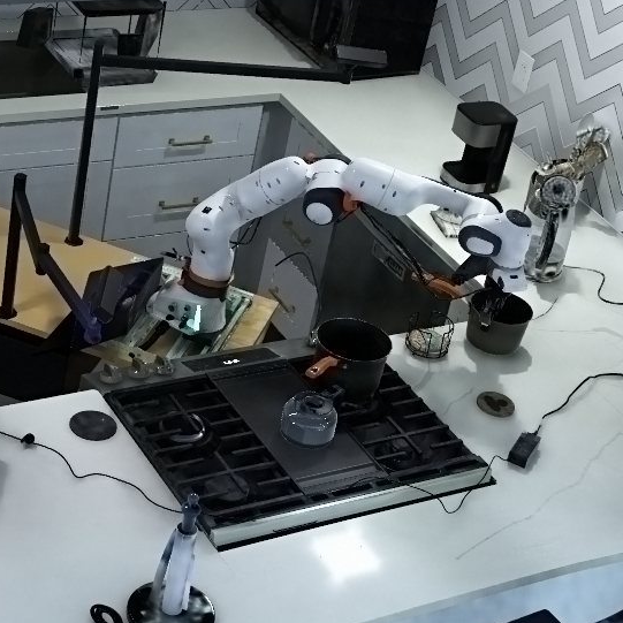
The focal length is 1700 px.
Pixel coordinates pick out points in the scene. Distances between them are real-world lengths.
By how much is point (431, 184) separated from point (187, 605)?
139.4 cm

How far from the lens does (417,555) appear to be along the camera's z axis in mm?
3784

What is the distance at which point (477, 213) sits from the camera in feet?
14.13

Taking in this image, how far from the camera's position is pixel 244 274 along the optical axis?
19.930ft

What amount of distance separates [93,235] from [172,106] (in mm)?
511

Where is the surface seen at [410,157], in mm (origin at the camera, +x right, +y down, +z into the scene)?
(314, -490, 5429)

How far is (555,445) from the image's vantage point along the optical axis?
4245 millimetres

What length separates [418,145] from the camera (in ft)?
18.07

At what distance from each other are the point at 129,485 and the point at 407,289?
1.64 metres

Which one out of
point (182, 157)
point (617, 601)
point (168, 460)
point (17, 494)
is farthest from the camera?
point (182, 157)

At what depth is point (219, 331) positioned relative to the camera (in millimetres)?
4661

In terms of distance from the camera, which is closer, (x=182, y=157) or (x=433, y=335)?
(x=433, y=335)

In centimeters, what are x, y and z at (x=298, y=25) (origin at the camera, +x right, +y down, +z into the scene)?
(-4.4, -98.1, 588.3)

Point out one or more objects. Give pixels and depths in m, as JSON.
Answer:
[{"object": "dark pot", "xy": [339, 348], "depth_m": 4.287}]

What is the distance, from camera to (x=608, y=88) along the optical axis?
5.22 meters

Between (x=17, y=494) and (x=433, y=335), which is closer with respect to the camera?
(x=17, y=494)

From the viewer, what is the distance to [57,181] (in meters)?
5.41

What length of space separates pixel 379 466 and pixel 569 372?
0.80 metres
